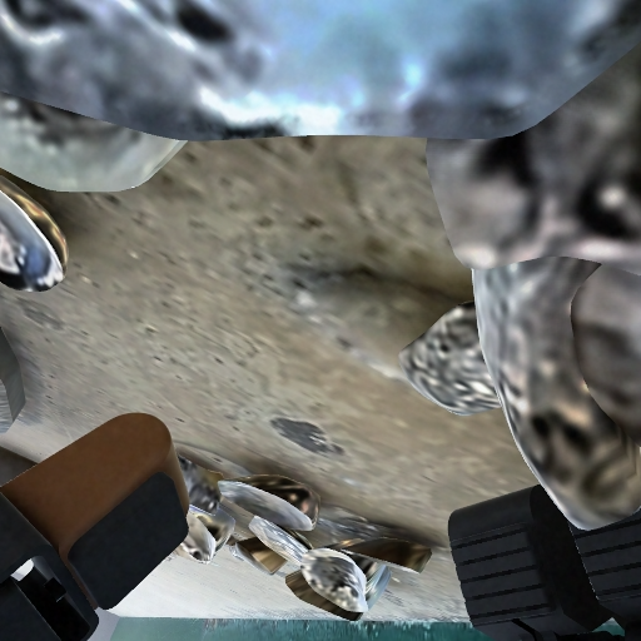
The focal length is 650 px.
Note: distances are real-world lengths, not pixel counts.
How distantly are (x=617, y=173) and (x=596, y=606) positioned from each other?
10.7cm

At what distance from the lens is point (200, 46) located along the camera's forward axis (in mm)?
60

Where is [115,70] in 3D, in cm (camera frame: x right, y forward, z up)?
(-2.0, 6.5, 2.5)

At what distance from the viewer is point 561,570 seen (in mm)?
133

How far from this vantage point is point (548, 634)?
0.443 feet

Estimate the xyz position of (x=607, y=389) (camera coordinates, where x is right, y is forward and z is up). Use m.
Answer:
(0.037, 0.083, -0.009)

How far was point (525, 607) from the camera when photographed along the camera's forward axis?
0.13 meters

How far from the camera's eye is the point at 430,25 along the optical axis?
5.2 cm

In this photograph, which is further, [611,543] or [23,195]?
[23,195]

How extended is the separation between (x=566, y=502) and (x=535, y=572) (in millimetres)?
51

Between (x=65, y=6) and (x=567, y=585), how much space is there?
0.13m

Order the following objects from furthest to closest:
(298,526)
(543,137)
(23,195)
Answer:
(298,526), (23,195), (543,137)

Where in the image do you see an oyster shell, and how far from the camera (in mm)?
(339, 577), 355 mm

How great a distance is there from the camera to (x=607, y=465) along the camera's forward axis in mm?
83

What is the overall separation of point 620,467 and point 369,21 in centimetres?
6.2

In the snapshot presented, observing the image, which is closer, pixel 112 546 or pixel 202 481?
pixel 112 546

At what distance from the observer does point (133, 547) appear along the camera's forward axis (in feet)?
0.39

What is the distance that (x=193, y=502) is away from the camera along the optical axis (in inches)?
12.83
